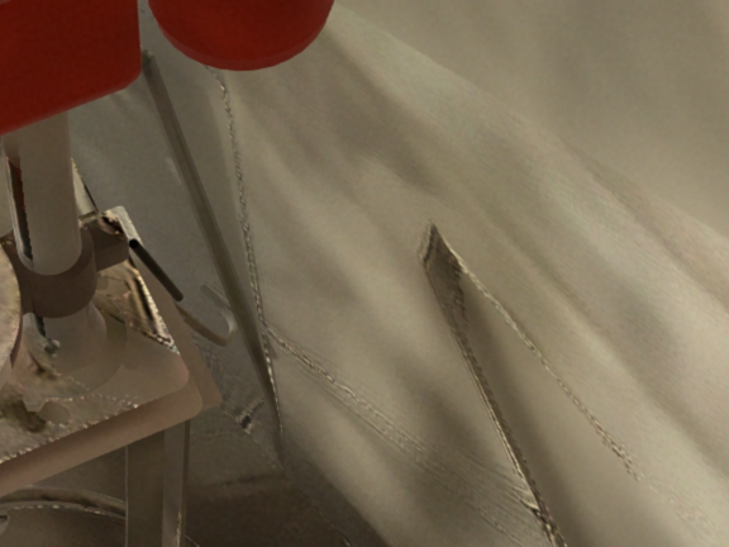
1. Please verify whether the lens is less than 6.5 meters from the point at column 86, row 143.
Yes.
2. Report the depth value at the point at column 13, row 144. (in metres)
About 2.15 meters.
3. What is the distance between the camera and the point at column 57, row 405 (metres)?
The camera is 2.42 meters from the point at column 57, row 405.
